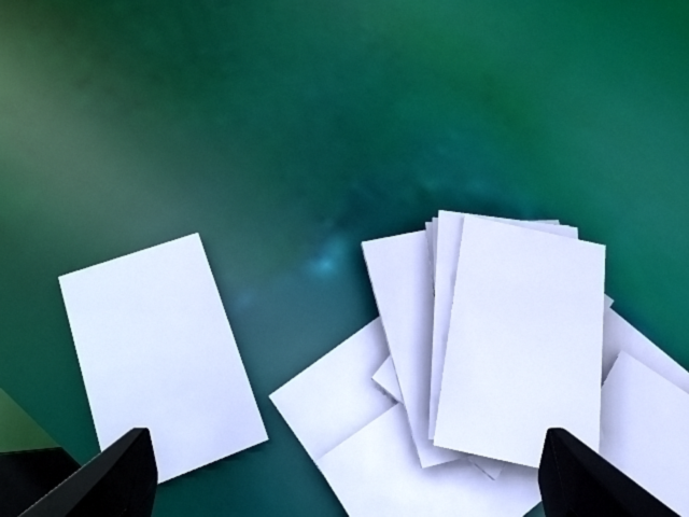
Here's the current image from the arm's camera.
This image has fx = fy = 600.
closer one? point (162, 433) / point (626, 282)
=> Point (162, 433).
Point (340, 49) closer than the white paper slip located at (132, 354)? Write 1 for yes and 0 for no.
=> 0
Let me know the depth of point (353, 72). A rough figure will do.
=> 27 centimetres.
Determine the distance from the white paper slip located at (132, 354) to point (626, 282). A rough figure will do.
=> 19 centimetres.
